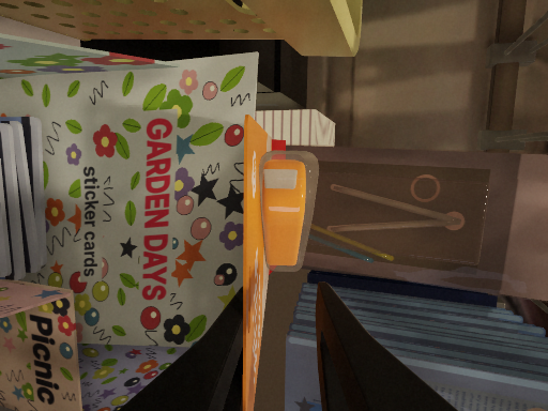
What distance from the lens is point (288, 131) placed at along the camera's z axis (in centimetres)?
33.0

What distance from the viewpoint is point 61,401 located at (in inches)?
6.22

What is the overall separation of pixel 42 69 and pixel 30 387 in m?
0.150

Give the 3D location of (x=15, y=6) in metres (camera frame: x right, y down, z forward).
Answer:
(-0.124, -0.095, 0.161)

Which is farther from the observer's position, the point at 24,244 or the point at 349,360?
the point at 24,244

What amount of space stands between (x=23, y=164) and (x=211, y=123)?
0.086 metres

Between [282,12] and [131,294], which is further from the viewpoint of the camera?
[131,294]

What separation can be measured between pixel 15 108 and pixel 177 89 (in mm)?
83

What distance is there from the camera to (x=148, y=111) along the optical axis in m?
0.139

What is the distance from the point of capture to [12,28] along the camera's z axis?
0.600 feet

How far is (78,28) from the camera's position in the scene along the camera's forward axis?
19.1cm

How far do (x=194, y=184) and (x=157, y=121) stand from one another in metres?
0.031

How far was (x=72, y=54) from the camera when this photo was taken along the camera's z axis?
11.7cm

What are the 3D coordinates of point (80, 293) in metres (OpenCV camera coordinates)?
(-0.090, 0.041, 0.156)

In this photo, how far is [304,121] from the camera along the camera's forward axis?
324 millimetres

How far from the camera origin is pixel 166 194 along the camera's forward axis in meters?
0.140

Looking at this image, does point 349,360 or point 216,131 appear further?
point 216,131
